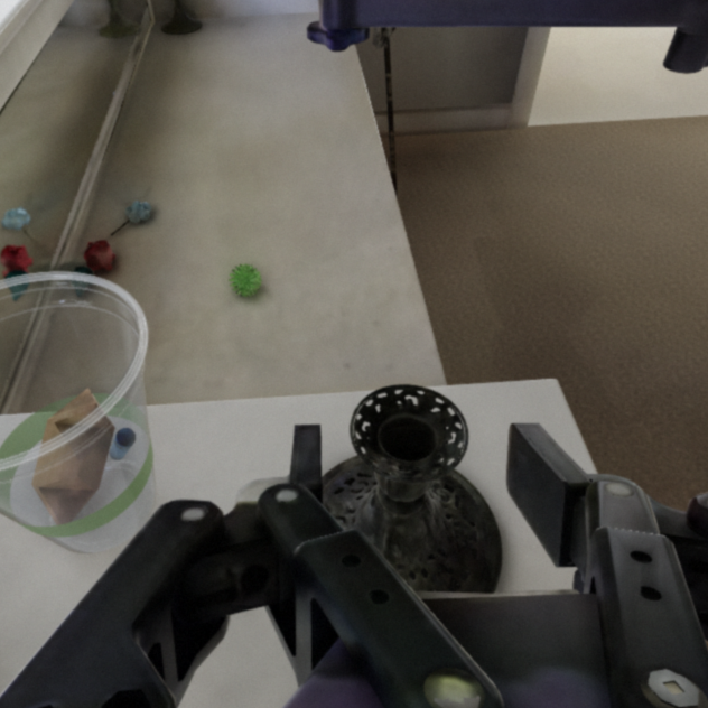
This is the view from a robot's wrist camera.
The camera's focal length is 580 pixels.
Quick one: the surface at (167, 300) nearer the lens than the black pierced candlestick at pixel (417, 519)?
No.
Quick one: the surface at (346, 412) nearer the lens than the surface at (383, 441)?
No.
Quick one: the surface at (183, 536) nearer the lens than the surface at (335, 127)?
Yes.
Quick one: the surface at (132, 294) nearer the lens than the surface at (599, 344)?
Yes.
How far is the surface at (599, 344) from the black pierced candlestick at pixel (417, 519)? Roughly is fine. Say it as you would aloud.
One hundred seventy-eight centimetres.
